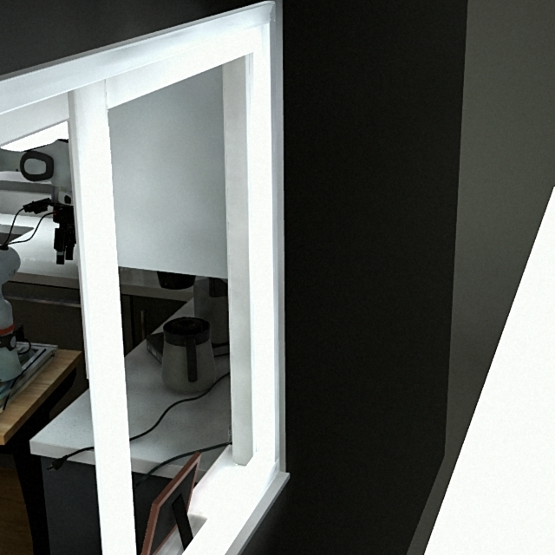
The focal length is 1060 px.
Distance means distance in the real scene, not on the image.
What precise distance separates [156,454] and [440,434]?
195.3 cm

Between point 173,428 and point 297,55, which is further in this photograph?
point 173,428

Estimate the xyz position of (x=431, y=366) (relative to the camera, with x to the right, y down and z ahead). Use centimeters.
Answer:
(57.1, 32.9, 391.6)

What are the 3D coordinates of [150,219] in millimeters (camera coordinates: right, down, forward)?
(-289, -131, 2405)

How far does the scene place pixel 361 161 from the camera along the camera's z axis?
2.589 meters

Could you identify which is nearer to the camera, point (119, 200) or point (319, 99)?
point (319, 99)

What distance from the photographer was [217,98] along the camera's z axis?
7.402ft

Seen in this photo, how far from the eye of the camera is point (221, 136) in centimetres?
228.2

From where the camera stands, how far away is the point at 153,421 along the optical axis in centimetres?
280.2

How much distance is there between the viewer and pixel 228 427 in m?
2.717

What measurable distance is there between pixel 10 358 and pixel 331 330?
1.197 metres

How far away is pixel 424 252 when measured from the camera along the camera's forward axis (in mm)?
3537

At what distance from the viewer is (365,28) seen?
249.6cm

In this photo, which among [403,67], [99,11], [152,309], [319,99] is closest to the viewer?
[99,11]

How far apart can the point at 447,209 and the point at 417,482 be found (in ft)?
3.324

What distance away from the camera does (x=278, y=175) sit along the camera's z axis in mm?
2029

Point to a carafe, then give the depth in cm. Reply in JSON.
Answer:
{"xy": [197, 360], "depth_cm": 293.5}

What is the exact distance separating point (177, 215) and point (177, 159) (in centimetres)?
12.9
